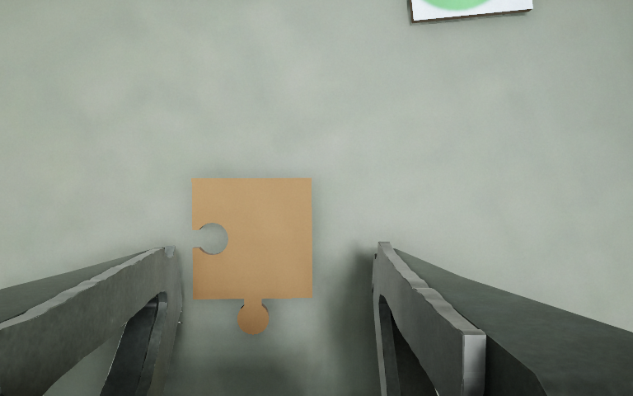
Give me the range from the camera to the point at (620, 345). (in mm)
Maybe 52 millimetres.

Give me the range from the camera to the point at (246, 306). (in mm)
Maybe 128 millimetres.

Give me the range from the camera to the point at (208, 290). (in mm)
Maybe 128 millimetres.

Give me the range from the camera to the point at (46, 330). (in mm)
Maybe 64 millimetres.

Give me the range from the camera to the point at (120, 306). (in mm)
Maybe 85 millimetres.

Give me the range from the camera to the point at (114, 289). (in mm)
Maybe 83 millimetres.

